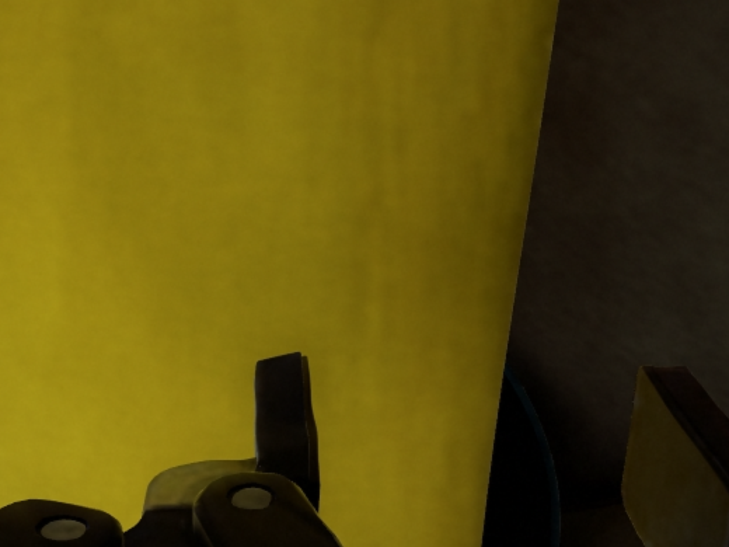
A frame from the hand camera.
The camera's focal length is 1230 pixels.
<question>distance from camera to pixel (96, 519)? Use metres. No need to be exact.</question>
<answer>Around 0.12m</answer>
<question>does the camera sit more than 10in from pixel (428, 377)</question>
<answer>Nope</answer>
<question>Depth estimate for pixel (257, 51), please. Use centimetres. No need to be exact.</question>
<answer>Around 18cm</answer>
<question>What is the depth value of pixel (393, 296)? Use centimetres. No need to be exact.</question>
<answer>Around 20cm</answer>
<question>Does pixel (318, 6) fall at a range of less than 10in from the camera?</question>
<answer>Yep</answer>
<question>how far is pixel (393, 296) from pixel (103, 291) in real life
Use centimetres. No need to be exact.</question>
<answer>Around 5cm</answer>
